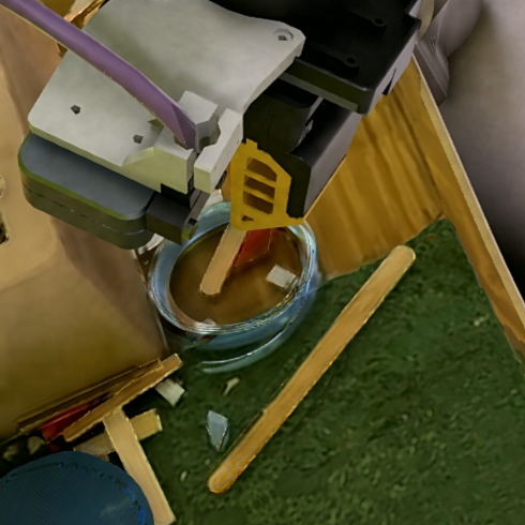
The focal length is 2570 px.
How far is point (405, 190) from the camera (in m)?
0.957
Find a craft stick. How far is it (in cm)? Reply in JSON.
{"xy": [258, 432], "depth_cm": 92.2}
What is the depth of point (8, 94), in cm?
90.8
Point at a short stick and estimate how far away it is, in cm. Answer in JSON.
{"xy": [163, 515], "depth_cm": 91.9}
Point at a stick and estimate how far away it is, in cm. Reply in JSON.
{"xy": [58, 414], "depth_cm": 94.8}
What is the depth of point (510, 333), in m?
0.918
